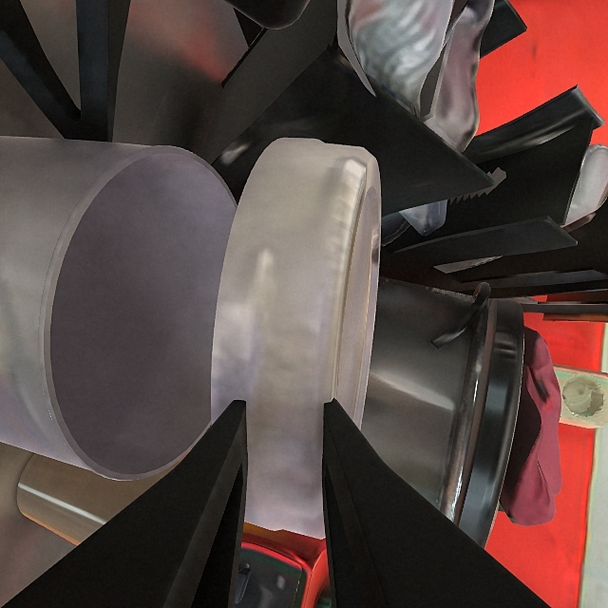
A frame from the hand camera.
Please tell me the depth of pixel (512, 326) as seen from the camera.
A: 6.1 in
B: 8.7 in
C: 12.4 in
C
Hey, which is nearer the camera, the lilac lid @ (318, 211) or pixel (110, 297)?
A: the lilac lid @ (318, 211)
B: pixel (110, 297)
A
Estimate the real-world distance between pixel (84, 195) and the lilac lid @ (318, 211).
A: 8.1 in
B: 4.6 in
C: 2.6 in
C
need distance pixel (61, 116) to pixel (348, 238)
A: 4.8 in
B: 3.2 in
C: 10.6 in
D: 7.1 in
A
In this picture, how far from the camera is pixel (84, 195)?
A: 2.5 in
B: 4.9 in
B
Which is more close to camera, pixel (318, 46) or pixel (61, 116)?
A: pixel (318, 46)
B: pixel (61, 116)
B
Let me know the depth of pixel (348, 238).
A: 4.3 in
B: 3.0 in
C: 6.2 in
D: 2.0 in
A
How far back from the lens is pixel (89, 184)?
A: 10.3 in
B: 5.1 in
B
